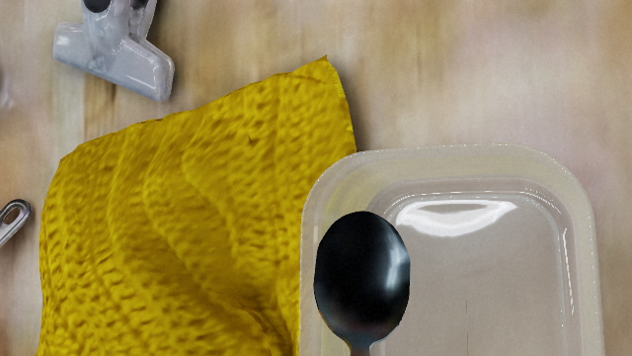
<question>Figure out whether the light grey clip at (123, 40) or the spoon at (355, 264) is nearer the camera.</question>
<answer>The closer one is the spoon.</answer>
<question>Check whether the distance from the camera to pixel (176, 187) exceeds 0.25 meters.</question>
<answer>yes</answer>
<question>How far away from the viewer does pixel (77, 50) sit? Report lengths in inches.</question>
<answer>Its depth is about 15.5 inches.</answer>
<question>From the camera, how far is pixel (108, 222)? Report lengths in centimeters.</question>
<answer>About 31.6 centimeters.</answer>
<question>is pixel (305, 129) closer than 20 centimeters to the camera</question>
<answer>no</answer>
